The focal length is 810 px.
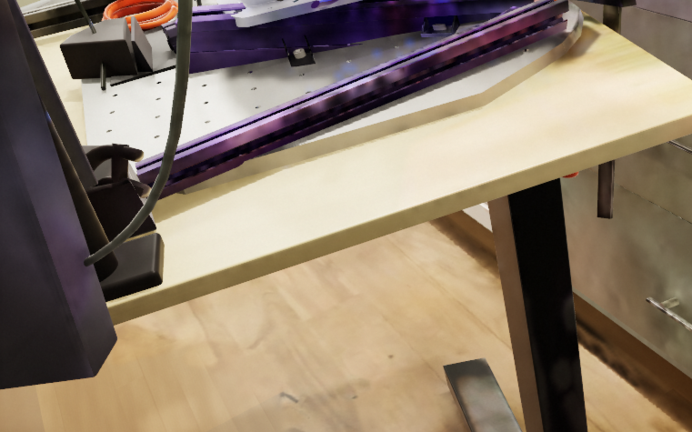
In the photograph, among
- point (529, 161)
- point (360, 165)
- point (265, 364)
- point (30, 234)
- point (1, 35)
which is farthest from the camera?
point (265, 364)

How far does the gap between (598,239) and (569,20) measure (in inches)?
30.42

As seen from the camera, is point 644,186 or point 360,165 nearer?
point 360,165

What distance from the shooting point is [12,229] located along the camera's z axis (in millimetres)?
401

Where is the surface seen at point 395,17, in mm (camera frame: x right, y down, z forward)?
(41, -166, 681)

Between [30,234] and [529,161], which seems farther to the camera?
[529,161]

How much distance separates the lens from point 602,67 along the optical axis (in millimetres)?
578

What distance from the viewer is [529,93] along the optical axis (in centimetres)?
57.2

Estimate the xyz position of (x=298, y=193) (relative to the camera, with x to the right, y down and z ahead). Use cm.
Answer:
(-3.1, -1.5, 53.3)

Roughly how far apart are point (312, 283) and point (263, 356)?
251mm

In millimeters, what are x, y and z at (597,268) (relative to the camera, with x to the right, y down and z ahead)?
(431, 90, 1390)

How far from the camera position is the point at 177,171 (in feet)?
1.780

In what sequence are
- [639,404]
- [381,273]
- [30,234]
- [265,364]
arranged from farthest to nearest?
1. [381,273]
2. [265,364]
3. [639,404]
4. [30,234]

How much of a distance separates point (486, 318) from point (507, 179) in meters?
1.257

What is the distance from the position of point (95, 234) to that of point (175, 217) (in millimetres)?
80

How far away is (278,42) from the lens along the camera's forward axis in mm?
717

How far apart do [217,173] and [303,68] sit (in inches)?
6.51

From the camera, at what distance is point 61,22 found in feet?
3.255

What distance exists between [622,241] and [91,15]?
85.4cm

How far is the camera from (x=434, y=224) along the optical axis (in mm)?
2045

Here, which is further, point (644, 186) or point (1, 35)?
point (644, 186)

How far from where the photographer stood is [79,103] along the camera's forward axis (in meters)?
0.785

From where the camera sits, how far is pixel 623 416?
55.91 inches
